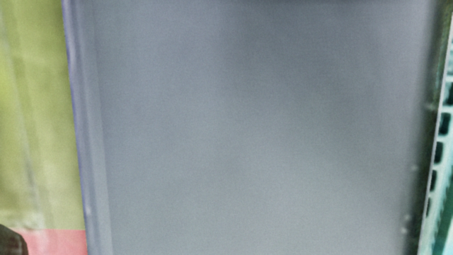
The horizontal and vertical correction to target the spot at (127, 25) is 0.023 m left and 0.036 m up.
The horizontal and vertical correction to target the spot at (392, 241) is 0.033 m right and 0.010 m down.
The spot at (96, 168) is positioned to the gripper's left.
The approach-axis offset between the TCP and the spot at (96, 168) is 0.012 m.
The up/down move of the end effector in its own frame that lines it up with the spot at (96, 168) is 0.007 m up.
